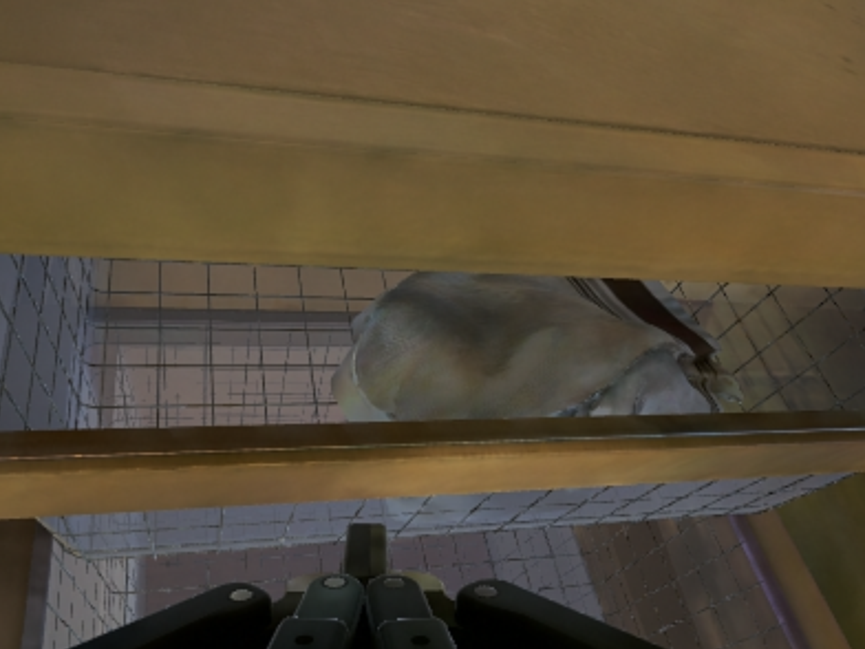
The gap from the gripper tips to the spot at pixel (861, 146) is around 17.1 centimeters.
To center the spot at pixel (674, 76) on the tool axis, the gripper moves 8.1 centimeters to the right and 12.9 centimeters up.
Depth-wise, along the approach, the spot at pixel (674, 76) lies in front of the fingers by 1.3 centimeters.
